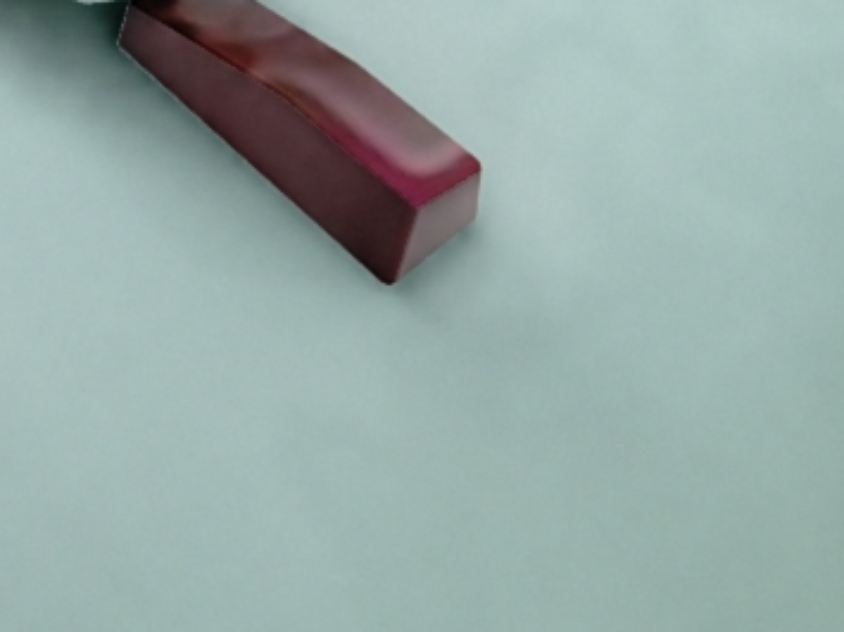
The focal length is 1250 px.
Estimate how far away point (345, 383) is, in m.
0.45
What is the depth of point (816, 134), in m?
0.53
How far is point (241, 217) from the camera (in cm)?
48.5
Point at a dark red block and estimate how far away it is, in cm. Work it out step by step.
Pixel: (357, 124)
Opposite edges: (252, 165), (349, 57)
Apparent size = √((349 − 252)² + (165 − 57)²) = 145 px
Real size ≈ 5.8 cm
Depth = focal length × real size ÷ apparent size = 1250 × 5.8 ÷ 145 = 50.0 cm
